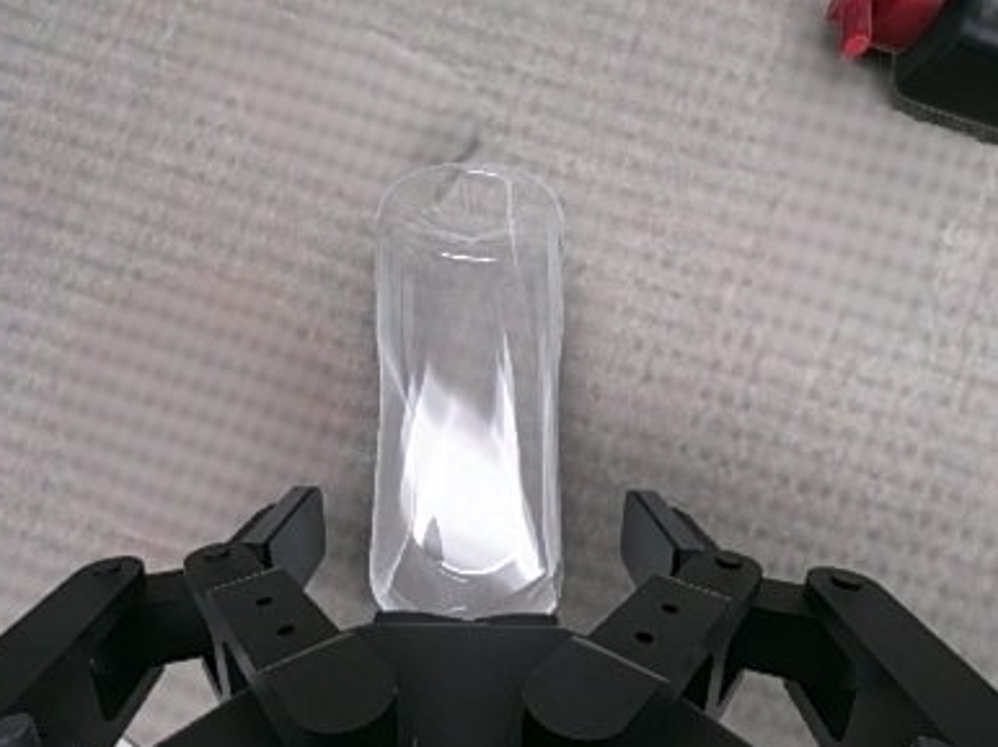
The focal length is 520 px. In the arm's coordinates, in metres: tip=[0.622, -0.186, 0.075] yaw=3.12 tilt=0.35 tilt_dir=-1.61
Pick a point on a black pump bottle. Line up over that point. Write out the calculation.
Black pump bottle: at (981, 9)
Spot straight below the gripper: (473, 501)
Gap right in the picture ≈ 0.166 m
Gap up in the picture ≈ 0.166 m
Picture right, in the arm's axes = (cos(yaw), sin(yaw)) = (cos(3.12), sin(3.12)) = (-1.000, 0.022)
Picture up, in the arm's axes = (-sin(yaw), cos(yaw)) = (-0.022, -1.000)
Move = gap right * picture right + gap up * picture up = 0.166 * (-1.000, 0.022) + 0.166 * (-0.022, -1.000) = (-0.170, -0.162) m
Goal = tip + move = (0.622, -0.186) + (-0.170, -0.162) = (0.452, -0.348) m
Length of the move = sqrt((-0.170)^2 + (-0.162)^2) = 0.235 m
Lined up before the move (within 0.02 m)? 0.235 >= 0.02, so no
